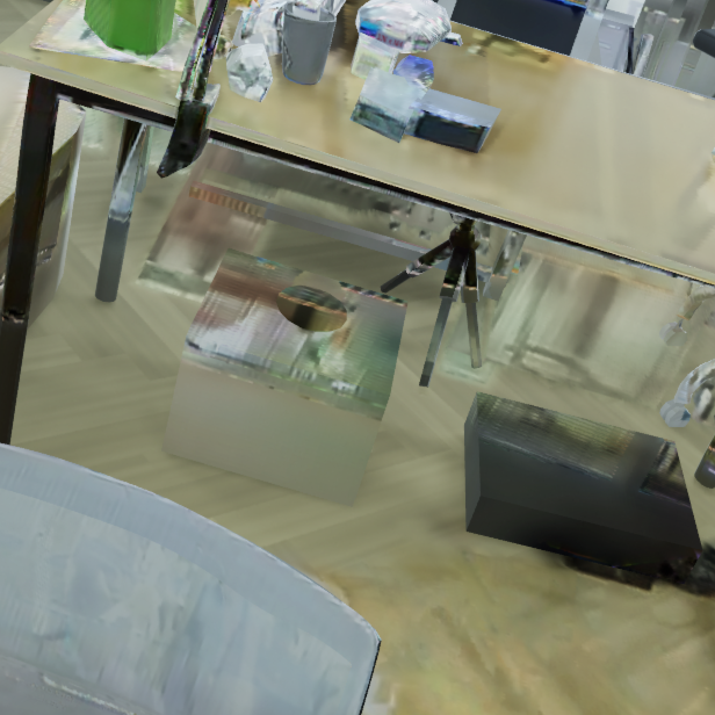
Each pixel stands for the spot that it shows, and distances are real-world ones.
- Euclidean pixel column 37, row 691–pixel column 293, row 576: 10 in
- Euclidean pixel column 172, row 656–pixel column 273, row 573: 4 in
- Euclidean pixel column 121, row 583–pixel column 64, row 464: 4 in
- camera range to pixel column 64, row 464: 40 in
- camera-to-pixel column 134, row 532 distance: 40 in
